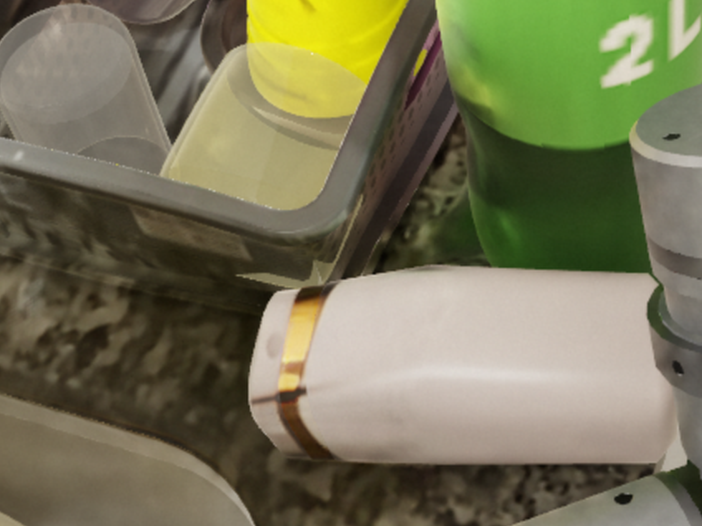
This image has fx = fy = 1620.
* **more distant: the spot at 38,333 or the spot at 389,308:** spot at 38,333
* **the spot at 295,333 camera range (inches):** 24.3
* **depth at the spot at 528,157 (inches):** 23.2
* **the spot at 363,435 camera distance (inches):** 24.1
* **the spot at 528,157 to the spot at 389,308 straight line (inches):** 3.0
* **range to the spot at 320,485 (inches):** 25.6
